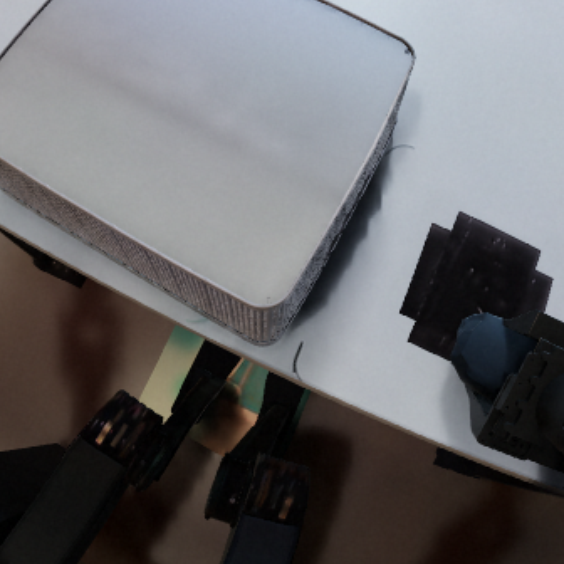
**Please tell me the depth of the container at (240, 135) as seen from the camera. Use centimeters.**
39.5 centimeters

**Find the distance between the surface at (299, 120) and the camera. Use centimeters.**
40.0 centimeters

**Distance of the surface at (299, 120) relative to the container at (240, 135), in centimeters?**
4.7 centimeters

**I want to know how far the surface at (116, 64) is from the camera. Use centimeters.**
40.3 centimeters

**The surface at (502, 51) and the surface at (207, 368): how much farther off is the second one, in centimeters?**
55.7 centimeters

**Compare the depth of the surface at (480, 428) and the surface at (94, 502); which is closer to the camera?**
The surface at (480, 428)

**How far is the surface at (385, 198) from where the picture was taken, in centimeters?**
52.2 centimeters

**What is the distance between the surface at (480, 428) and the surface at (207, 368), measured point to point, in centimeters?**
80.2 centimeters

